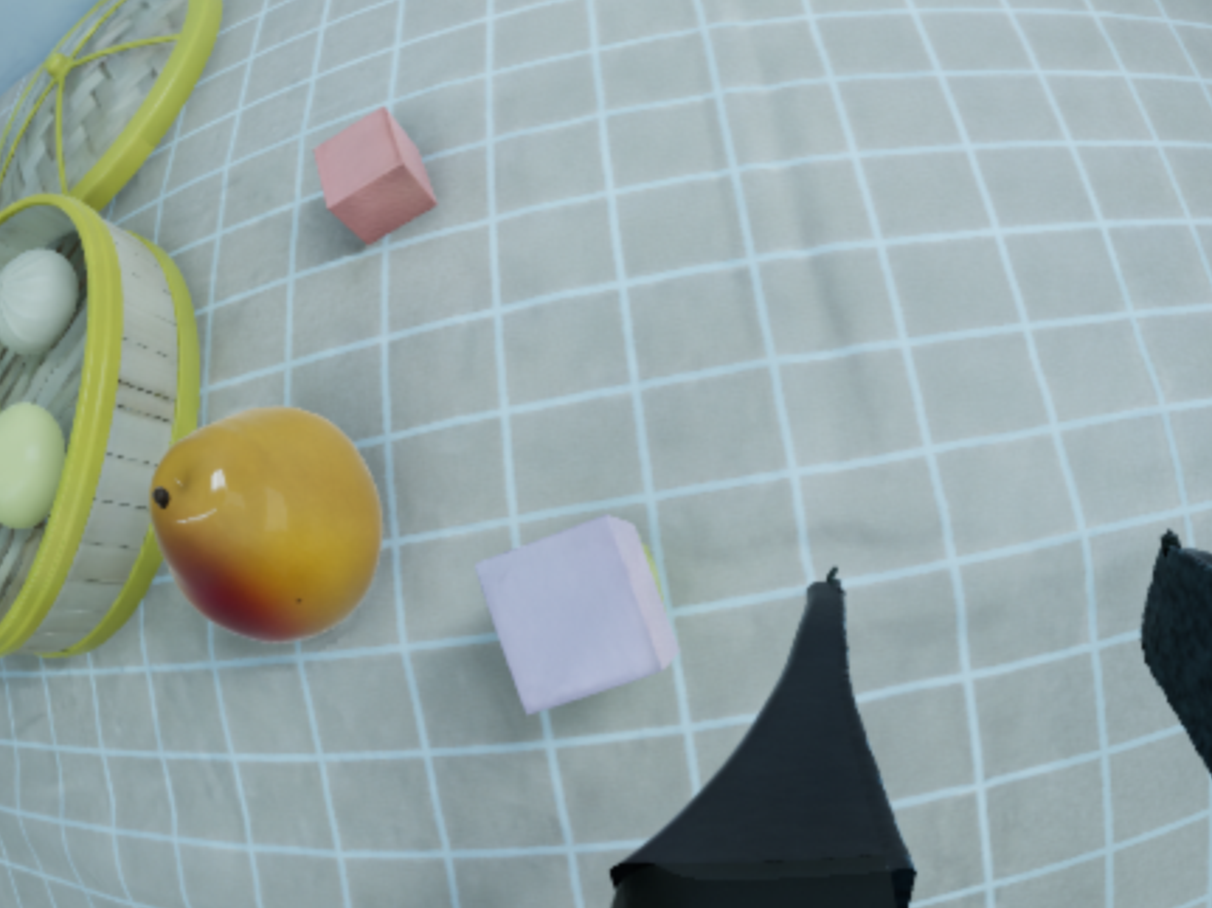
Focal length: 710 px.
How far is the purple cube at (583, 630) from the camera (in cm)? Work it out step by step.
Real span ≈ 3.7 cm
Edges: (550, 537), (604, 688)
Span in pixels = √((604 − 550)² + (688 − 537)²) = 160 px
Depth = focal length × real span / span in pixels = 710 × 3.7 / 160 = 16.4 cm
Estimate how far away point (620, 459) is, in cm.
23.8
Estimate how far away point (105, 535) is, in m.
0.21
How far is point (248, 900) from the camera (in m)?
0.22
